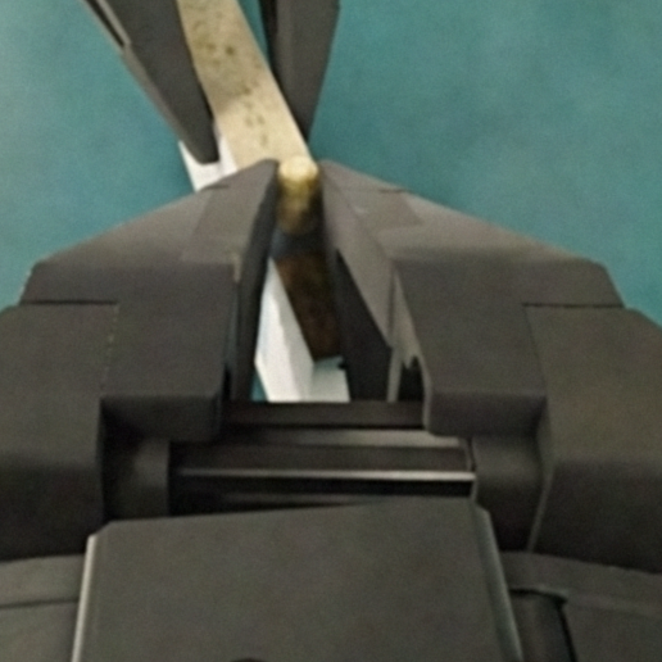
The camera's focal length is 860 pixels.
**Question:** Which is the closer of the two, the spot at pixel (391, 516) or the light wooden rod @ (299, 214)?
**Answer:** the spot at pixel (391, 516)

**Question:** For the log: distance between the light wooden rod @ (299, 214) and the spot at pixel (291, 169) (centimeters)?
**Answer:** 1.0 cm

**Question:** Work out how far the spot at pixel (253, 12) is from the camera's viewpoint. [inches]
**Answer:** 11.4 in

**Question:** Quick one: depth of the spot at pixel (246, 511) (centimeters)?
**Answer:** 9.2 cm

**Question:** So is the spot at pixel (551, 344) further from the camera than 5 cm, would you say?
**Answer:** yep

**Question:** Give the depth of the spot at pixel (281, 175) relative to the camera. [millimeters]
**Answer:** 160 mm

